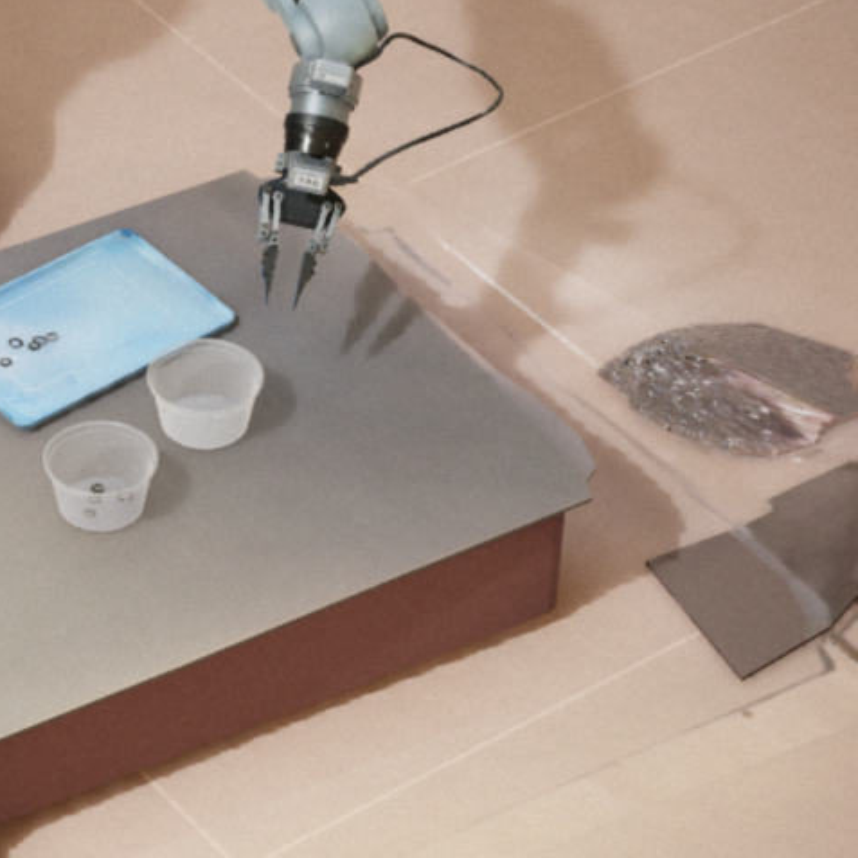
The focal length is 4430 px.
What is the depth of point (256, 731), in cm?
455.0
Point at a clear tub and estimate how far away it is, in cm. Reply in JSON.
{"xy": [101, 441], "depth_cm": 457.3}
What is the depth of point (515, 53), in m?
5.47
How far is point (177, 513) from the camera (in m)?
4.55
